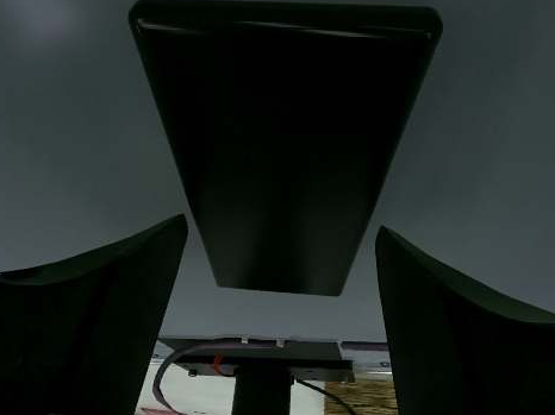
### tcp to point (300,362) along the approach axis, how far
Estimated 0.011 m.

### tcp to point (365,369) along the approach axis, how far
Estimated 0.018 m.

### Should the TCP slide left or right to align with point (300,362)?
Looks like right.

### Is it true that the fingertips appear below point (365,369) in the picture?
No.

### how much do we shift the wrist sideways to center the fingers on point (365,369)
It's 0.101 m right.

